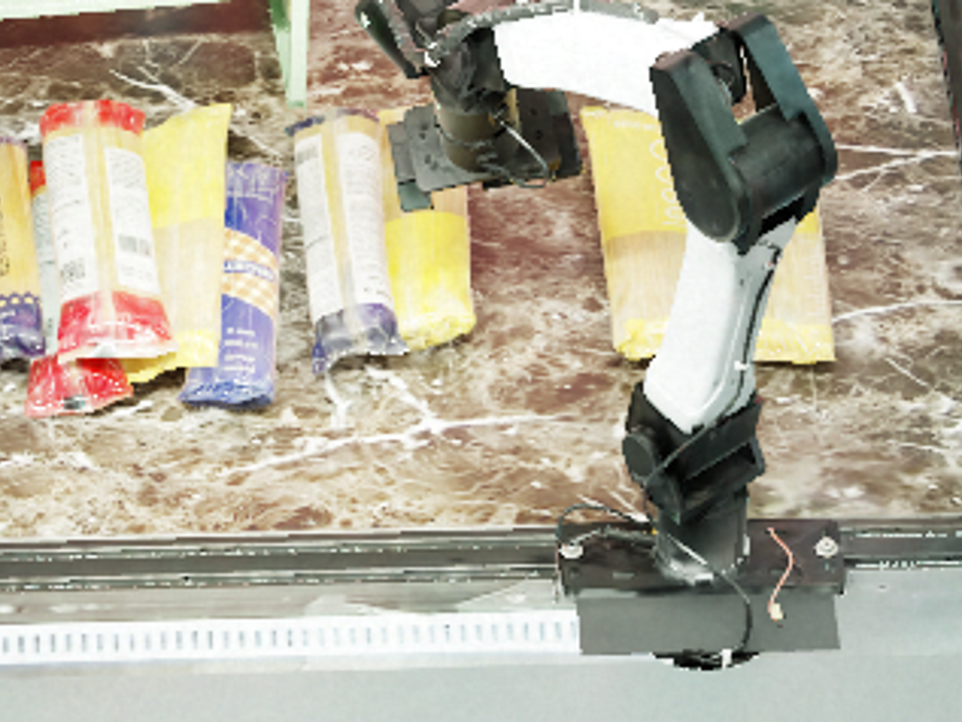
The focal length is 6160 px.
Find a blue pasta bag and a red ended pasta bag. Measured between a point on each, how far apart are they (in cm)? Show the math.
Blue pasta bag: pixel (262, 204), depth: about 458.1 cm
Red ended pasta bag: pixel (89, 153), depth: about 457.1 cm
Gap across the image: about 13.4 cm
Depth gap = 458.1 - 457.1 = 1.0 cm
Straight-line distance = sqrt(gap across the image^2 + depth gap^2) = sqrt(13.4^2 + 1.0^2) = 13.4 cm
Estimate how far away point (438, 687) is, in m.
4.24
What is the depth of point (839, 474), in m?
4.40
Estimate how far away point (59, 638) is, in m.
4.28
